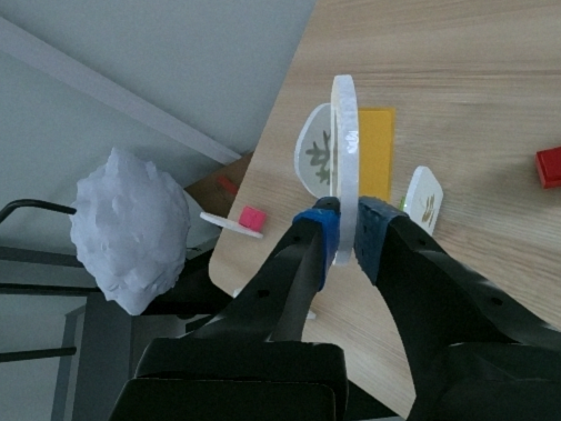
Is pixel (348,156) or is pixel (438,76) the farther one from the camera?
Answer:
pixel (438,76)
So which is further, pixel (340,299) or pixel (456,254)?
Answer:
pixel (340,299)
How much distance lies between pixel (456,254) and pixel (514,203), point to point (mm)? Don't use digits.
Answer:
seventy-five millimetres
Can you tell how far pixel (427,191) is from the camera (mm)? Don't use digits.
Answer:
two hundred sixty-seven millimetres
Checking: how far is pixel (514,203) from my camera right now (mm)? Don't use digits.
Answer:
two hundred seventy-three millimetres
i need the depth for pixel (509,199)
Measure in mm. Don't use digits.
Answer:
two hundred seventy-seven millimetres
